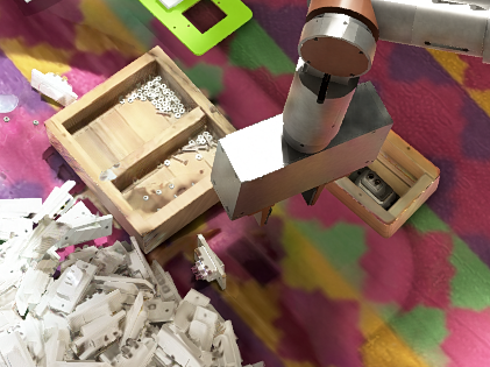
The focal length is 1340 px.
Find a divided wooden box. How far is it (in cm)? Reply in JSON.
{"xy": [165, 122], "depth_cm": 138.5}
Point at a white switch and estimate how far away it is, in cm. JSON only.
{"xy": [210, 267], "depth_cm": 129.4}
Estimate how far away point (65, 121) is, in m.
1.346
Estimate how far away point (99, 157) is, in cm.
136.5
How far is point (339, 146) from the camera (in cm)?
111.3
